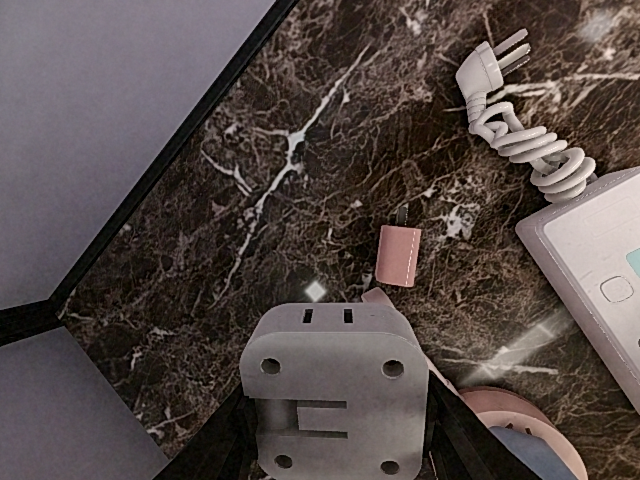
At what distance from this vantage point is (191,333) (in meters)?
0.259

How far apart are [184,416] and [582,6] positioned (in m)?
0.515

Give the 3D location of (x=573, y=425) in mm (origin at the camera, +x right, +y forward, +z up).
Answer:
(204, 192, -149)

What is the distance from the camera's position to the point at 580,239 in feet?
0.521

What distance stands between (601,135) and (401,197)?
0.149m

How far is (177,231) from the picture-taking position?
0.256 m

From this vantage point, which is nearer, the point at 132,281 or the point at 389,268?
the point at 389,268

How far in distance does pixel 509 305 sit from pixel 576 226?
7.5cm

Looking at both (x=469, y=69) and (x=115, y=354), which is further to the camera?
(x=115, y=354)

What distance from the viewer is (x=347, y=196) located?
8.61 inches

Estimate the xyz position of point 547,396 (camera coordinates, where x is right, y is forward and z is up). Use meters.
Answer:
(0.186, 0.195, -0.128)

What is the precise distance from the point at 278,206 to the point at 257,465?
272 mm

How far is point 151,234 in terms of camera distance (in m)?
0.263

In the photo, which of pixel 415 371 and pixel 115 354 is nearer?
pixel 415 371

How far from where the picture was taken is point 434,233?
0.206 m

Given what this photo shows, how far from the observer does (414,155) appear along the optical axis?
0.675ft

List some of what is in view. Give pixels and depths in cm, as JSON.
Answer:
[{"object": "white long power strip", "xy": [602, 261], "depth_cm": 15.7}, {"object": "white square plug", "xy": [345, 385], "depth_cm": 7.1}, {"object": "orange pink plug", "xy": [395, 248], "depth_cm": 17.2}]

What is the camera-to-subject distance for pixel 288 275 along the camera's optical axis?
0.234 meters
